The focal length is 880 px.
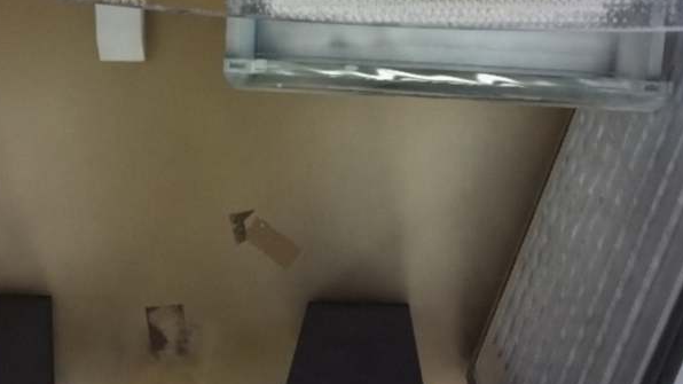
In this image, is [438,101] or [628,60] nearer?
[628,60]

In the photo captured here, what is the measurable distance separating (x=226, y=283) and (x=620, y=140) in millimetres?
597

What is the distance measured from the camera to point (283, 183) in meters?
1.211

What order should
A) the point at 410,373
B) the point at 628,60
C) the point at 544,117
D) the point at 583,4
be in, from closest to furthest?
the point at 583,4 → the point at 628,60 → the point at 410,373 → the point at 544,117

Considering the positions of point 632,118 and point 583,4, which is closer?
point 583,4

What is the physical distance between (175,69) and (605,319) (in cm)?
70.6

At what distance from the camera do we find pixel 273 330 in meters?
1.238

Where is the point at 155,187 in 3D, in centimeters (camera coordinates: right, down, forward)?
(-25.6, -0.6, 121.7)

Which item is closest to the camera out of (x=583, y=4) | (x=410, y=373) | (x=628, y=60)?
(x=583, y=4)

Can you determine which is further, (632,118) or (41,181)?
(41,181)

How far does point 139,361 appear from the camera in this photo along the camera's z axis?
125.0cm

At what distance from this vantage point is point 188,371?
4.101 ft

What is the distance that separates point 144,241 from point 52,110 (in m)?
0.217

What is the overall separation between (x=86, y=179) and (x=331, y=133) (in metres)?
0.344

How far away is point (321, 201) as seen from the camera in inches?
47.73

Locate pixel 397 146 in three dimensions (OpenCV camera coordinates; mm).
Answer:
(75, -62, 1199)

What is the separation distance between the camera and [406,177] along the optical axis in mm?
1204

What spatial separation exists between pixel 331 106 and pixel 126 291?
387 mm

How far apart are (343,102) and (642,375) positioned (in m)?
0.667

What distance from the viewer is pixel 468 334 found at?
48.42 inches

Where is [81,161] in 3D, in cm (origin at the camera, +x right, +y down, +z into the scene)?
(-35.6, -4.2, 121.6)

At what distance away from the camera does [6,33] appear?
47.13 inches

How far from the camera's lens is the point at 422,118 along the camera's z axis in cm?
119.4
